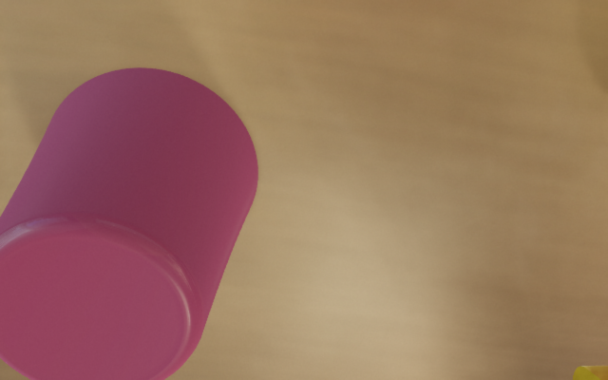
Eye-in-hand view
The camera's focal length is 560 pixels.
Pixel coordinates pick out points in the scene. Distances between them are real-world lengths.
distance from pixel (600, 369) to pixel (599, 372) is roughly 0.2 cm
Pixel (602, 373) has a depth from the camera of 8.7 cm.
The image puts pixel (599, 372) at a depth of 8.7 cm.
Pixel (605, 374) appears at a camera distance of 8.6 cm.
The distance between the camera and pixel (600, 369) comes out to 8.9 cm.
